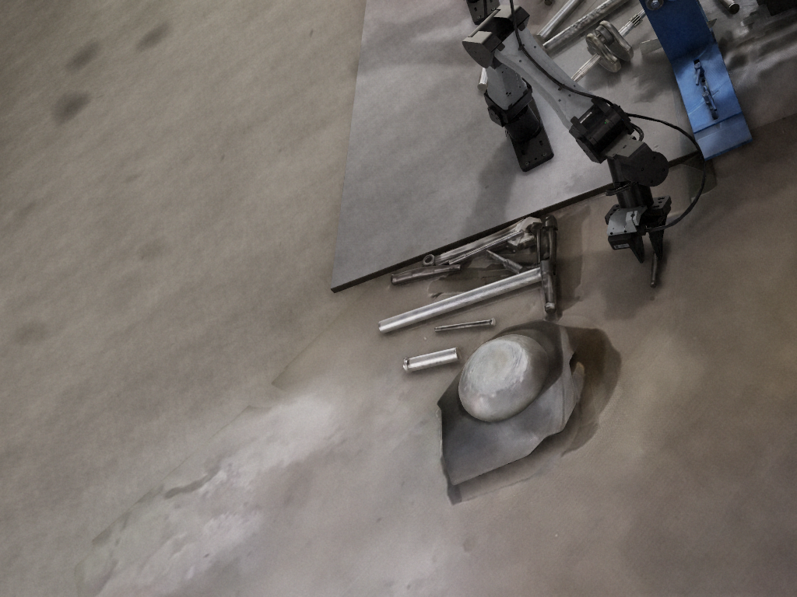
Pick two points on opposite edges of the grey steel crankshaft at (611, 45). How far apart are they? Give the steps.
Real size ≈ 9.8 cm
Opposite edges: (586, 37), (633, 53)
Size in pixels = √((633 - 586)² + (53 - 37)²) = 50 px
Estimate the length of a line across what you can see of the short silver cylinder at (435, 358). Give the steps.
Real size ≈ 11.3 cm
Opposite edges: (402, 366), (461, 353)
Size in pixels = √((461 - 402)² + (366 - 353)²) = 60 px
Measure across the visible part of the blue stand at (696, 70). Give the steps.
Real size ≈ 9.2 cm
Opposite edges: (676, 79), (723, 60)
Size in pixels = √((723 - 676)² + (79 - 60)²) = 51 px
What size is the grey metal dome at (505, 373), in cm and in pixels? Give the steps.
Real size ≈ 16.8 cm
Opposite edges: (467, 412), (537, 342)
Size in pixels = √((537 - 467)² + (412 - 342)²) = 99 px
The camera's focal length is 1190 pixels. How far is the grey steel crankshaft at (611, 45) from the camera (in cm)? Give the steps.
Distance = focal length · real size / size in pixels = 1190 · 9.8 / 50 = 233.2 cm
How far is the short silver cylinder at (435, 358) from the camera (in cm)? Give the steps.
Distance = focal length · real size / size in pixels = 1190 · 11.3 / 60 = 224.1 cm
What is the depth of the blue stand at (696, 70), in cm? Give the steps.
Distance = focal length · real size / size in pixels = 1190 · 9.2 / 51 = 214.7 cm
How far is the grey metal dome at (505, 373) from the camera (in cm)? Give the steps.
Distance = focal length · real size / size in pixels = 1190 · 16.8 / 99 = 201.9 cm
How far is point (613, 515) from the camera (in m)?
1.807
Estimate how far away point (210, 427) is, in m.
2.406
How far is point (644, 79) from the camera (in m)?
2.310
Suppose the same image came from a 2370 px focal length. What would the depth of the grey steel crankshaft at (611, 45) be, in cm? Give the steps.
Distance = focal length · real size / size in pixels = 2370 · 9.8 / 50 = 464.5 cm
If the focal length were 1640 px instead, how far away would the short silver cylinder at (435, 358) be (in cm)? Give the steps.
Distance = focal length · real size / size in pixels = 1640 · 11.3 / 60 = 308.9 cm
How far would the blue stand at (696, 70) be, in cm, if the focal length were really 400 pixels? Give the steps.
Distance = focal length · real size / size in pixels = 400 · 9.2 / 51 = 72.2 cm
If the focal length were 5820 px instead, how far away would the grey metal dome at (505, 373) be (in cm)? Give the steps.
Distance = focal length · real size / size in pixels = 5820 · 16.8 / 99 = 987.6 cm
